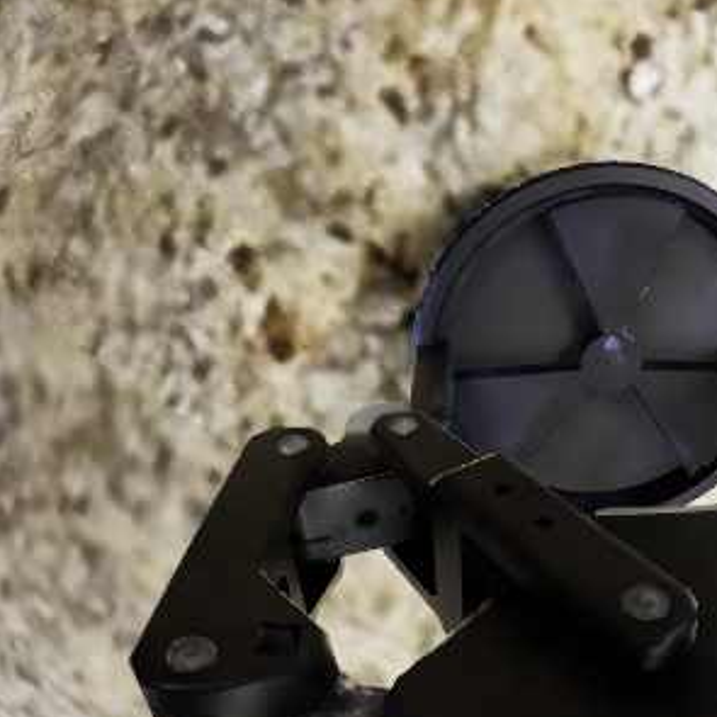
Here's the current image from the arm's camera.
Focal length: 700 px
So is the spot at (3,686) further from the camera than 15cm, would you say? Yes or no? yes
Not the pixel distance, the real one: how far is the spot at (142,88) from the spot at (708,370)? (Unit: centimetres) 15.8cm
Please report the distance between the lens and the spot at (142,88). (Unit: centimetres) 17.0cm
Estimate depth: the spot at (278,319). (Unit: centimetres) 18.5cm
